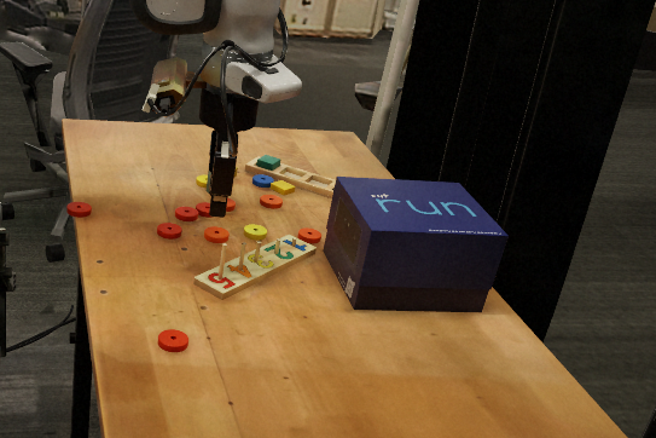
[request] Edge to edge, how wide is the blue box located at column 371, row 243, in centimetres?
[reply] Approximately 25.1 centimeters
